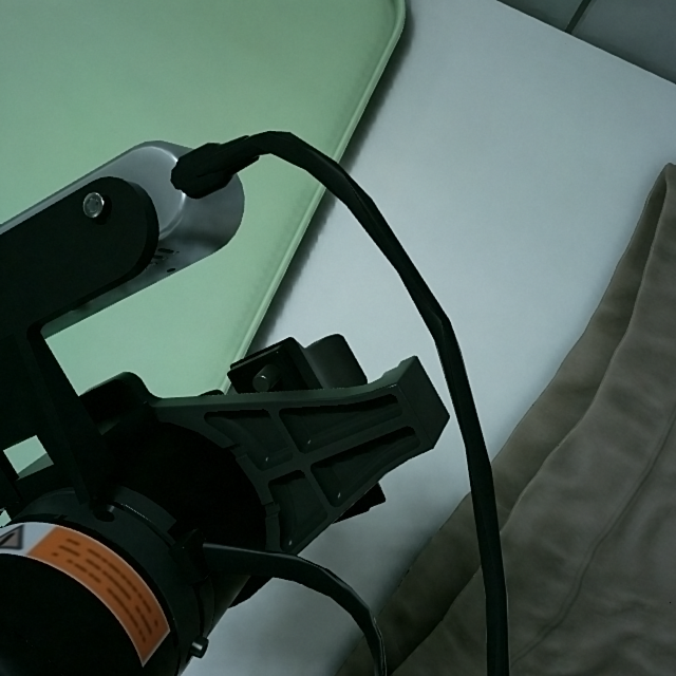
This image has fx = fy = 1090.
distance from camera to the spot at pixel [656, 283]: 52.9 cm
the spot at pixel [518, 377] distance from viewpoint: 53.2 cm
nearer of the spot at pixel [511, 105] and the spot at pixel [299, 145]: the spot at pixel [299, 145]
